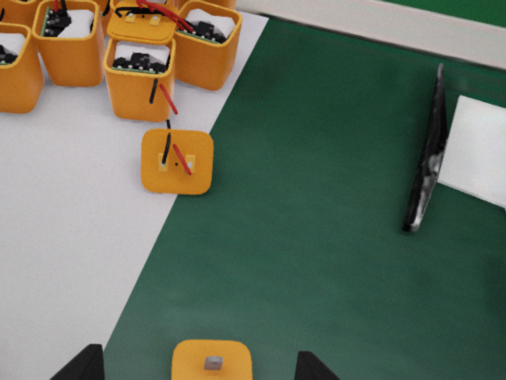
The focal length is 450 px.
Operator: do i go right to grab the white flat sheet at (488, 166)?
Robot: Yes
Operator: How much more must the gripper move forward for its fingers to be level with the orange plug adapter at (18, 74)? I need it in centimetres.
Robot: 14.3 cm
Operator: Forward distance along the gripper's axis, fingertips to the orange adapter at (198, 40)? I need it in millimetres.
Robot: 160 mm
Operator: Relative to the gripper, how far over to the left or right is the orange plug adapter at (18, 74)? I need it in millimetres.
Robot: Left 91 mm
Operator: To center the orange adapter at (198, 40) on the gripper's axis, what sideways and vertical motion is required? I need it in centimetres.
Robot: Left 0.3 cm and up 5.9 cm
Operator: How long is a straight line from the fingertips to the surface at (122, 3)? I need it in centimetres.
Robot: 19.7 cm
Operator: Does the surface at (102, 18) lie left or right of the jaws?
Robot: Left
